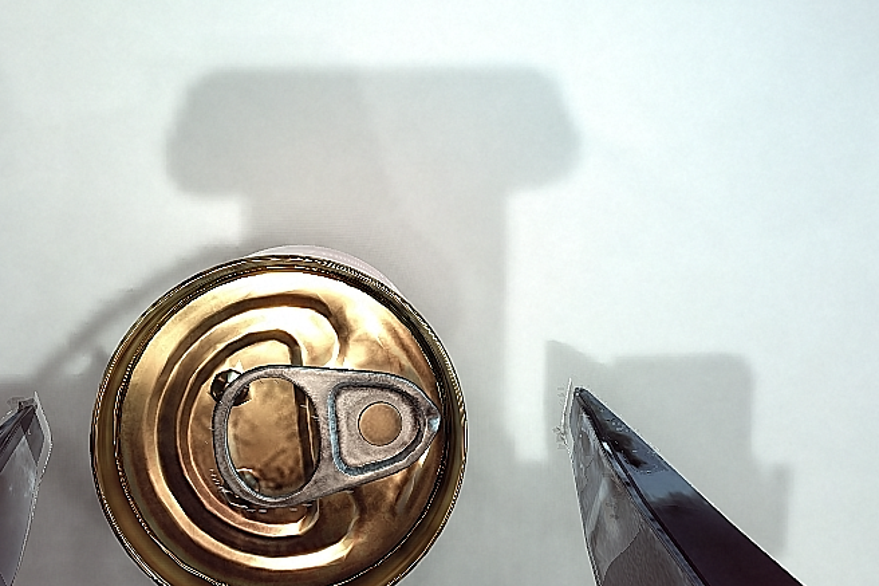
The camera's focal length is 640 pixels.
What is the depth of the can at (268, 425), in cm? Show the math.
True span: about 5.4 cm
Opposite edges: (91, 425), (467, 425)
Span in the image = 467 - 91 = 376 px
Distance from the camera = focal length * true span / span in the image = 640 * 5.4 / 376 = 9.2 cm
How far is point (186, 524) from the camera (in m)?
0.095
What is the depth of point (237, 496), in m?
0.095
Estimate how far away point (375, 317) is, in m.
0.096
